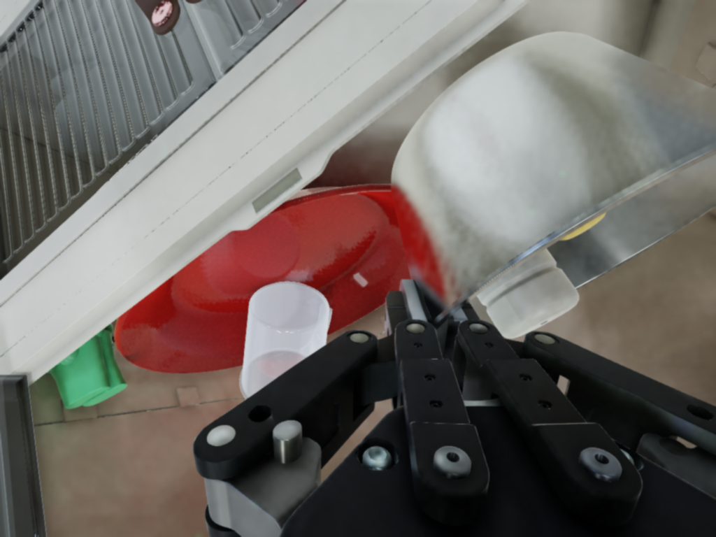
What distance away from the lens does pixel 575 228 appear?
4.14 inches

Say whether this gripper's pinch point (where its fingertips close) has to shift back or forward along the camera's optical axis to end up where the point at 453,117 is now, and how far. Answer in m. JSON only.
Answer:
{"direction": "back", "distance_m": 0.027}

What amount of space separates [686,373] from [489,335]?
308 mm

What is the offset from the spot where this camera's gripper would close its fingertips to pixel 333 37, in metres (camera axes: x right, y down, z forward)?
(-0.036, -0.112, 0.002)

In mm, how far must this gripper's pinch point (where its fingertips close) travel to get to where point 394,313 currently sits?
28

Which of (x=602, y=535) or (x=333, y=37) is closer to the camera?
(x=602, y=535)

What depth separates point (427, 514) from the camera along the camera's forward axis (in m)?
0.071

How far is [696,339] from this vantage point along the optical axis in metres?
0.329

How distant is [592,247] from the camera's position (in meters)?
0.225

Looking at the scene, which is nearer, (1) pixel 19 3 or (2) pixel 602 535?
(2) pixel 602 535

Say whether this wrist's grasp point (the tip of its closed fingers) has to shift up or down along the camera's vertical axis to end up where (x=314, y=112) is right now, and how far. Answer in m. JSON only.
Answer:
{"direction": "up", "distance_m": 0.079}

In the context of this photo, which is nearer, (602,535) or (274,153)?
(602,535)

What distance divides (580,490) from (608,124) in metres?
0.095

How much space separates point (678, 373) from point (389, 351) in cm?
32.6

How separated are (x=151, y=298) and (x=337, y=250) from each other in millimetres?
156

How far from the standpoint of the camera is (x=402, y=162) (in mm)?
168

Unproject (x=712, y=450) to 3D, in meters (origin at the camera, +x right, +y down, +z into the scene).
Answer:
(0.077, 0.039, 0.089)

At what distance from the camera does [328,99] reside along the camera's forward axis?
6.64 inches

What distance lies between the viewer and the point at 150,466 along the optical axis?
305mm

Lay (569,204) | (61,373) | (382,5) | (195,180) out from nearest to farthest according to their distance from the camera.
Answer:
1. (569,204)
2. (382,5)
3. (195,180)
4. (61,373)

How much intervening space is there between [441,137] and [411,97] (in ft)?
0.332

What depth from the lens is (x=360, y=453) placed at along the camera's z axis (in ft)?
0.284

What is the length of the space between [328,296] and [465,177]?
0.299 m

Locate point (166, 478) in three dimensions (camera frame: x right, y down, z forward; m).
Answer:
(-0.144, 0.158, 0.311)

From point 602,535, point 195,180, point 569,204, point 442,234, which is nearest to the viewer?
point 602,535

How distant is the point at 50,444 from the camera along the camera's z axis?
259mm

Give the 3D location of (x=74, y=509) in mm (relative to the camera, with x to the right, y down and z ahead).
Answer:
(-172, 146, 251)
